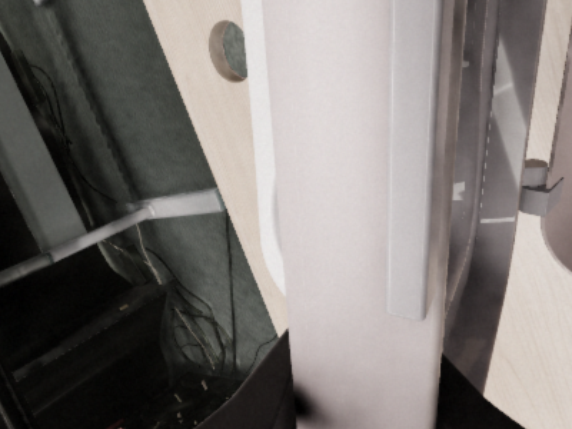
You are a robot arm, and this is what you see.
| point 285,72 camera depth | 60 mm. |
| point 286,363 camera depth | 90 mm. |
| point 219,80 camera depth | 493 mm. |
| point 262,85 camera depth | 172 mm. |
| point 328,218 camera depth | 64 mm. |
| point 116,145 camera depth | 1885 mm. |
